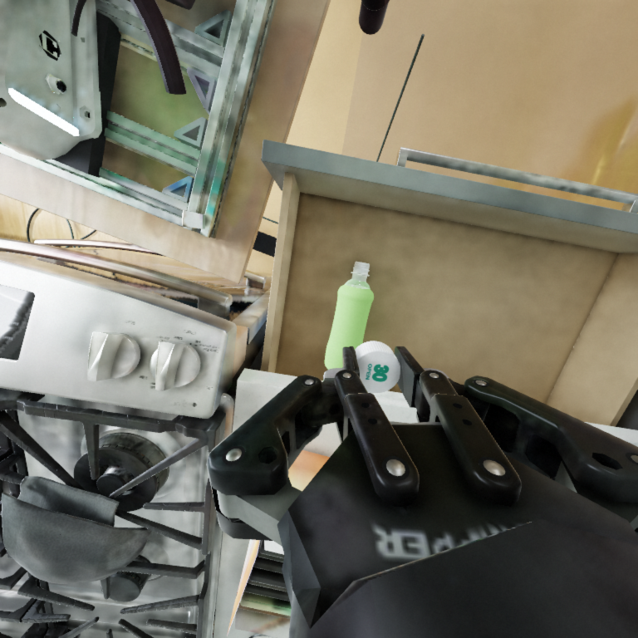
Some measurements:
**Question:** Give the 3D distance separating the range knob at (120,355) and the green bottle at (341,332).
**Answer:** Roughly 310 millimetres.

**Question:** Which is nearer to us in this shot, the spot at pixel (270,211) or the green bottle at (341,332)?
**Answer:** Should be the green bottle at (341,332).

**Question:** In terms of distance from the camera, does the spot at pixel (185,202) exceed the range knob at (120,355)?
**Answer:** yes

**Question:** Between the spot at pixel (620,448) and the grey cloth at (85,539), what's the distance?
**Answer:** I'd say 507 millimetres.

